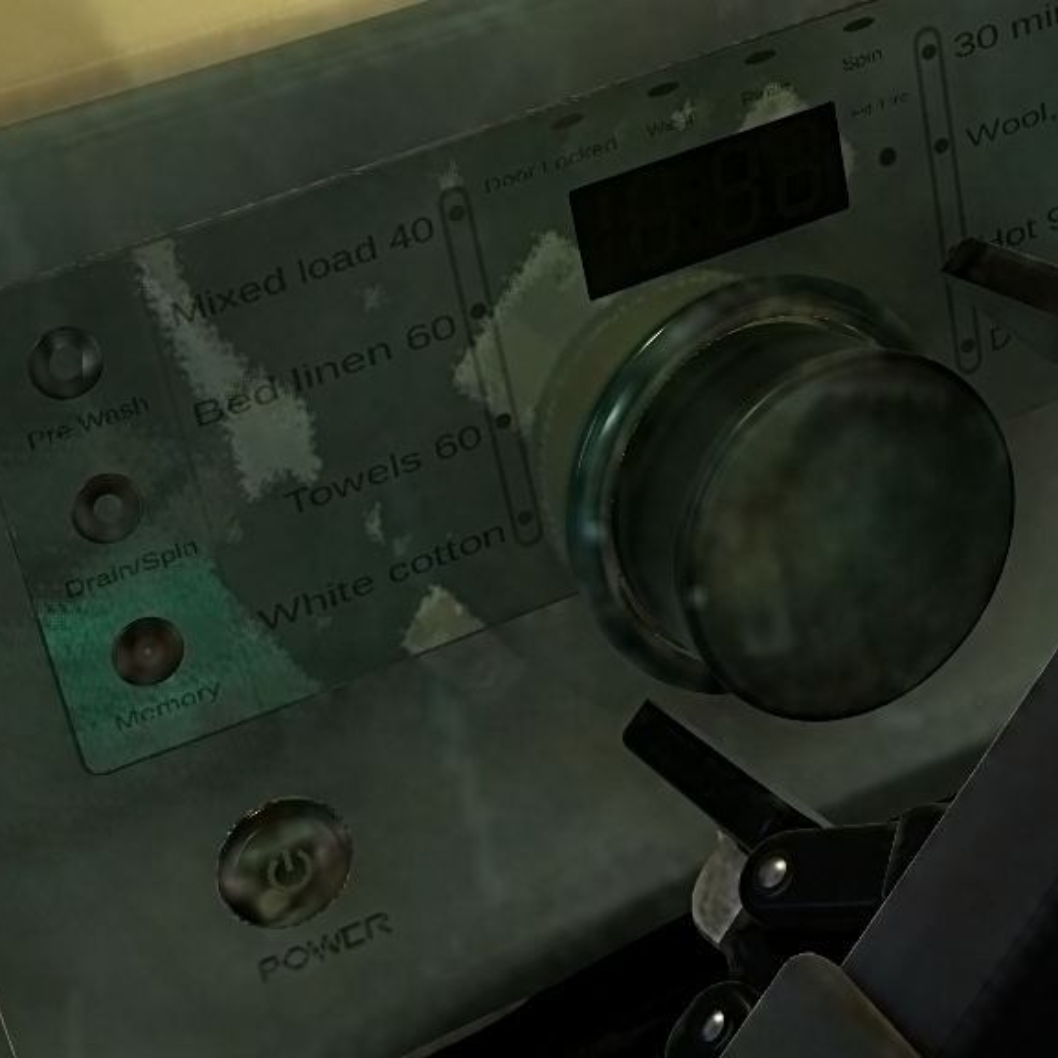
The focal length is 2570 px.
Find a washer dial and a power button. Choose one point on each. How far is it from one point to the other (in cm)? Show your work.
Washer dial: pixel (752, 555), depth ≈ 32.3 cm
Power button: pixel (303, 849), depth ≈ 33.7 cm
Offset in the image plane ≈ 6.9 cm
Depth offset = 33.7 - 32.3 = 1.4 cm
Straight-line distance = sqrt(offset in the image plane^2 + depth offset^2) = sqrt(6.9^2 + 1.4^2) = 7.0 cm
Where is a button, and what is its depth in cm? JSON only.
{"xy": [35, 362], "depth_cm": 30.3}
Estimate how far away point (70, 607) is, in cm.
31.5
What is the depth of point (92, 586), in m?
0.32
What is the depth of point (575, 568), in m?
0.34
